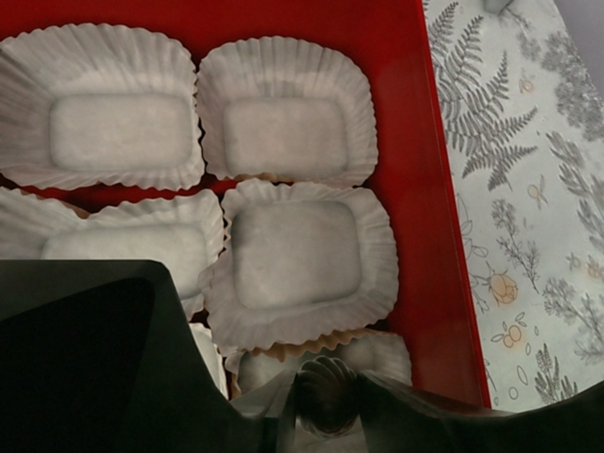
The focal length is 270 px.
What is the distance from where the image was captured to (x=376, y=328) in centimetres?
14.3

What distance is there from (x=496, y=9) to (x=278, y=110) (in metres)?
0.17

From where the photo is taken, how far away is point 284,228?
14.0cm

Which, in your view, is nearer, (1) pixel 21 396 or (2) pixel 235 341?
(1) pixel 21 396

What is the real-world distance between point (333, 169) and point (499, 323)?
0.13 m

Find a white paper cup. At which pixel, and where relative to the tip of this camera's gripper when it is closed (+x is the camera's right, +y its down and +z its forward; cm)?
(301, 134), offset (-1.0, -10.5, 3.7)

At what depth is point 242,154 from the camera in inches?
5.57

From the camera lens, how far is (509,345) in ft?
0.52

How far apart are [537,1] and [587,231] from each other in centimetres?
16.5

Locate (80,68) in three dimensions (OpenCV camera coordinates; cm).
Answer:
(-9.7, -6.9, 12.1)

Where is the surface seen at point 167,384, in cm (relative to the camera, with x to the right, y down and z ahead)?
(-0.8, 1.0, 1.7)

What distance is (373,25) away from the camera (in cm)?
12.1

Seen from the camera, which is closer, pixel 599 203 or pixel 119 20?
pixel 119 20

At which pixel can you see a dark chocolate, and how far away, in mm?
(338, 391), 100 mm

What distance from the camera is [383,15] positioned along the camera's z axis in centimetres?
11.5

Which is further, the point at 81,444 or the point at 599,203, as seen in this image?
the point at 599,203

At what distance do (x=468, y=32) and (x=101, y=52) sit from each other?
0.21 meters

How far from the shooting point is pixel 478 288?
0.16 m

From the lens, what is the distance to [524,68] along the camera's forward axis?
0.18 m
